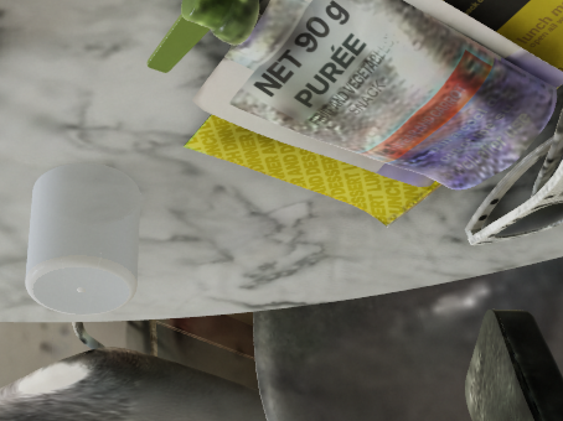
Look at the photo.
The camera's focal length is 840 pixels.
How wide do my fingers need to spread to hold the small white translucent cup at (66,237) (centimetres)? Leave out the unit. Answer: 4
Need to know how long the small white translucent cup at (66,237) is before moving on. [centimetres] Leave out the unit. Answer: 6
Compare the depth of the small white translucent cup at (66,237) and the food pouch at (476,94); which is closer to the camera? Answer: food pouch
